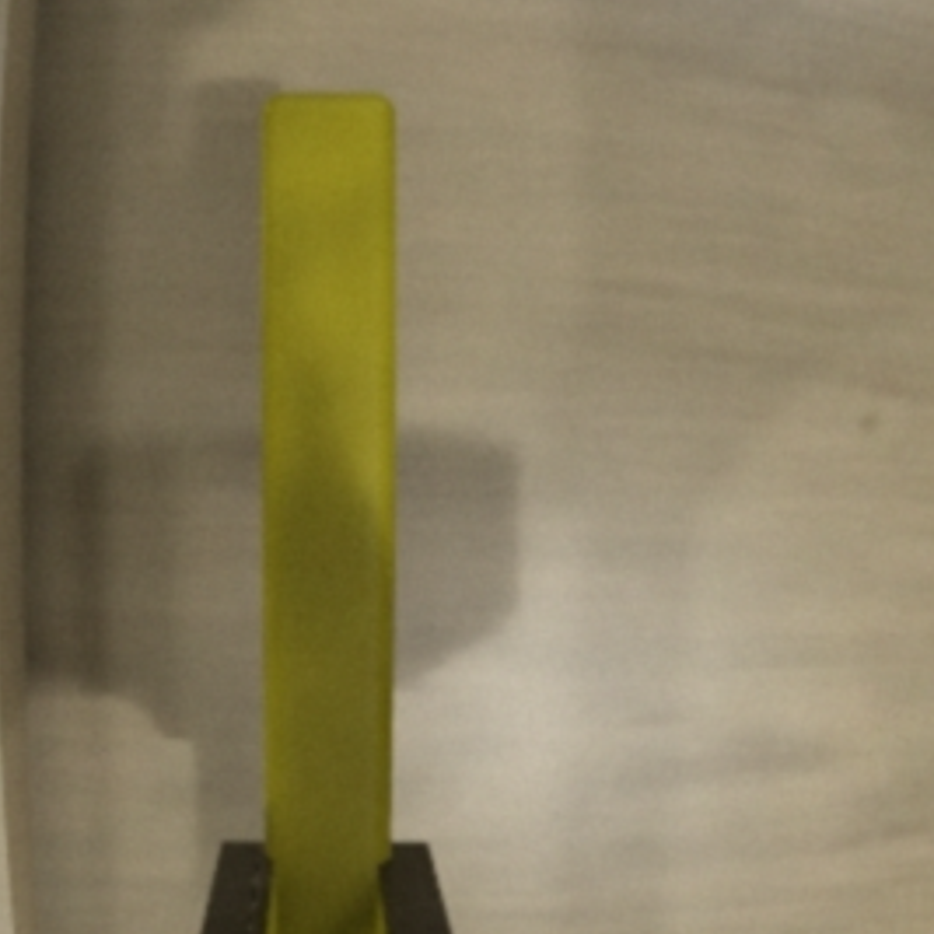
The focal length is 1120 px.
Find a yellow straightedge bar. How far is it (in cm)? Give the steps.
Location: (302, 337)
Opposite edges: (262, 678), (394, 678)
Span in pixels = 394 - 262 = 132 px
Real span ~ 1.5 cm
Depth = focal length * real span / span in pixels = 1120 * 1.5 / 132 = 12.7 cm
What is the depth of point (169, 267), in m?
0.184
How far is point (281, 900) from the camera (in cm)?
12.7
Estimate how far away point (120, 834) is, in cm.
19.4
